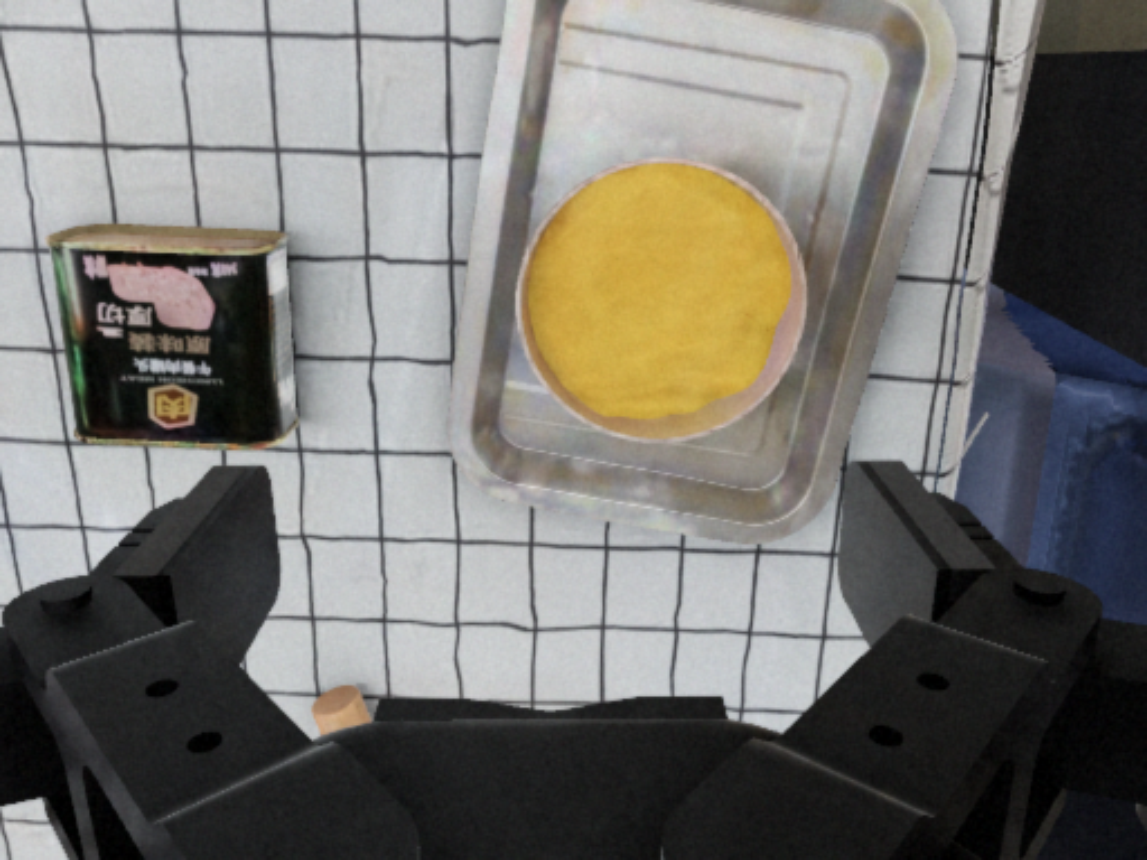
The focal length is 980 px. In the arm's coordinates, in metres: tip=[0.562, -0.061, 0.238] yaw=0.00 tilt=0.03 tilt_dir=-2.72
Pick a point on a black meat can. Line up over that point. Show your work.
Black meat can: at (133, 354)
Where the gripper would land: (582, 238)
Error right in the image ≈ -0.190 m
Error up in the image ≈ -0.047 m
Image right, in the arm's axes = (cos(yaw), sin(yaw)) = (cos(0.00), sin(0.00)) = (1.000, 0.000)
Image up, in the arm's axes = (-sin(yaw), cos(yaw)) = (0.000, 1.000)
Move = error right * image right + error up * image up = -0.190 * (1.000, 0.000) + (-0.047) * (0.000, 1.000) = (-0.190, -0.047) m
New position = tip + move = (0.562, -0.061) + (-0.190, -0.047) = (0.372, -0.108) m
Distance to move = sqrt((-0.190)^2 + (-0.047)^2) = 0.196 m
Lined up to begin with (within 0.02 m)? 0.196 >= 0.02, so no
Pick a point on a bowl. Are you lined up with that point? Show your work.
Bowl: at (789, 323)
Where the gripper would land: (582, 238)
Error right in the image ≈ 0.085 m
Error up in the image ≈ -0.035 m
Image right, in the arm's axes = (cos(yaw), sin(yaw)) = (cos(0.00), sin(0.00)) = (1.000, 0.000)
Image up, in the arm's axes = (-sin(yaw), cos(yaw)) = (0.000, 1.000)
Move = error right * image right + error up * image up = 0.085 * (1.000, 0.000) + (-0.035) * (0.000, 1.000) = (0.085, -0.035) m
New position = tip + move = (0.562, -0.061) + (0.085, -0.035) = (0.647, -0.096) m
Distance to move = sqrt(0.085^2 + (-0.035)^2) = 0.092 m
Lined up (within 0.02 m)? 0.092 >= 0.02, so no
